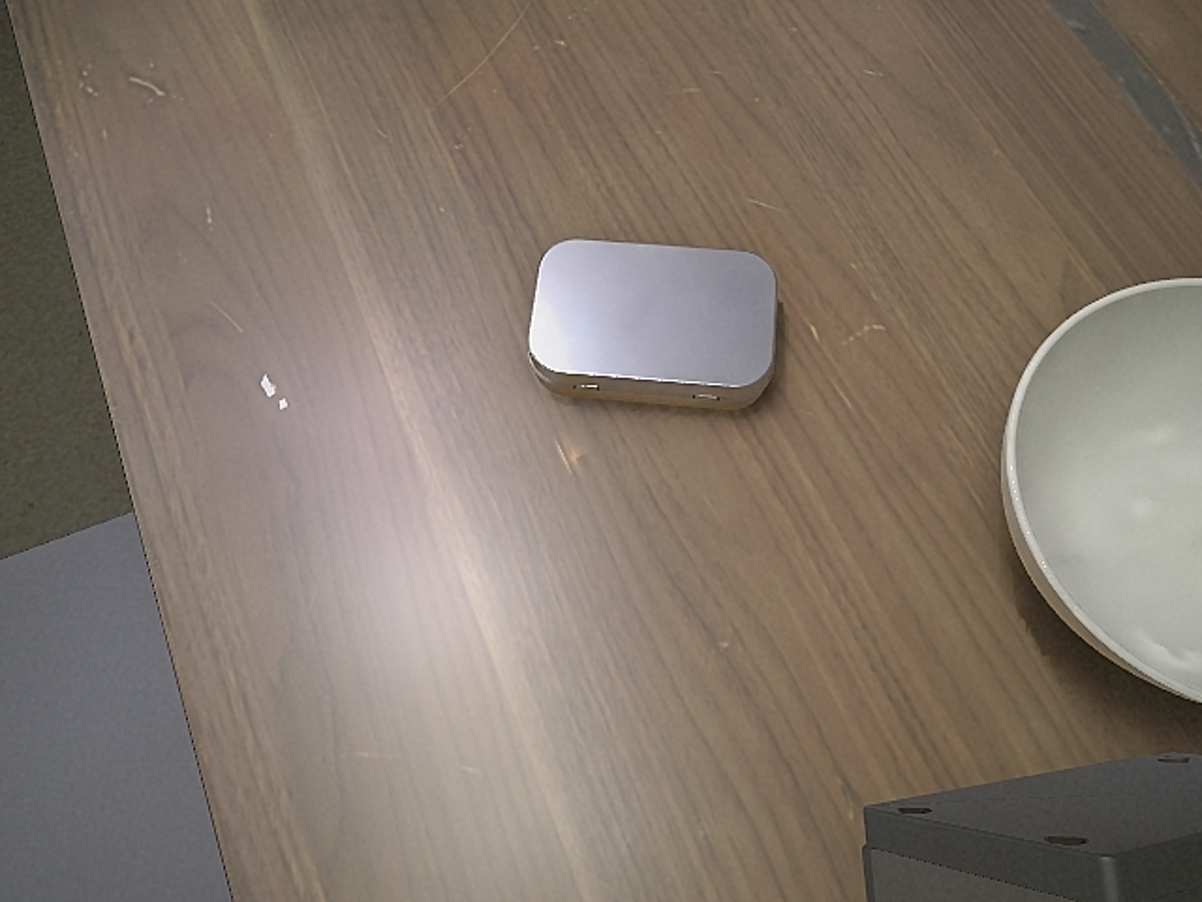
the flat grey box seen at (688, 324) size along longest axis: 9.4 centimetres
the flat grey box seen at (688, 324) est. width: 6.3 centimetres
